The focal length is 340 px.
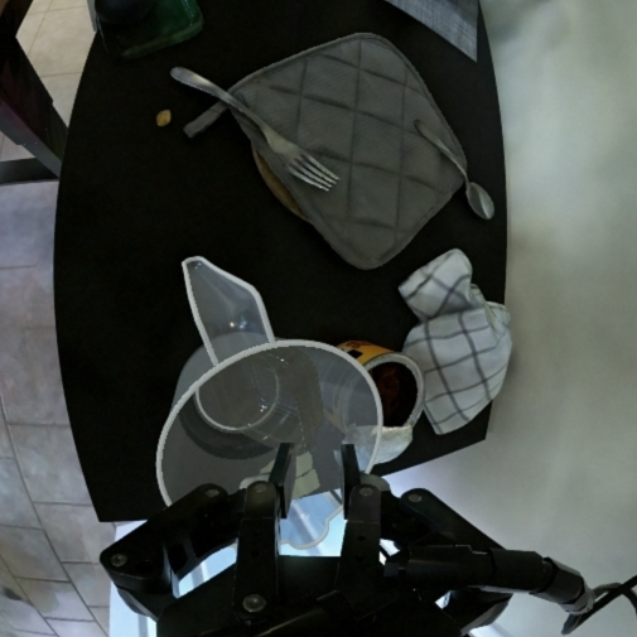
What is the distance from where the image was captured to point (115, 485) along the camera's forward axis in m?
0.243

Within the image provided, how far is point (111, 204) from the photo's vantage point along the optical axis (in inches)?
8.65

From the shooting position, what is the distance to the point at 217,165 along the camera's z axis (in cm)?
24.9

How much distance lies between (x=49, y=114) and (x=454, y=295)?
0.725m

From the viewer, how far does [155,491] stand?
25.9 centimetres

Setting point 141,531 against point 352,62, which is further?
point 352,62

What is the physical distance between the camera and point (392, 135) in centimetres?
28.4

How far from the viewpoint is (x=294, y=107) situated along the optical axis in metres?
0.245

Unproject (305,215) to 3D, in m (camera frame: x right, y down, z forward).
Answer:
(-0.011, -0.087, 0.274)

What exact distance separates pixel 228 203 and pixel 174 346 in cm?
12.3

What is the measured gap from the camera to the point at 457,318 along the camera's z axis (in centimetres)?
32.0

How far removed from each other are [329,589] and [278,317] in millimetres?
230

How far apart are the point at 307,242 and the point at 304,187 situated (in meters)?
0.049

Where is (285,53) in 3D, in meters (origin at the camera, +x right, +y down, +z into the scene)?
(-0.033, -0.251, 0.252)

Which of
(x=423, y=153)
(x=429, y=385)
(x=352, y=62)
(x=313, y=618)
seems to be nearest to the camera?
(x=313, y=618)

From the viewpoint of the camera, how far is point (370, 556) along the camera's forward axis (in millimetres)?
81

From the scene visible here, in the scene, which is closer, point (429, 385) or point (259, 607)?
point (259, 607)

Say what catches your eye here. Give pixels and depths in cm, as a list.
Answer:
- grey woven placemat [443, 10]: 31.2 cm
- grey pot holder [356, 85]: 26.4 cm
- white checked cloth [471, 377]: 32.0 cm
- silver fork [196, 81]: 21.8 cm
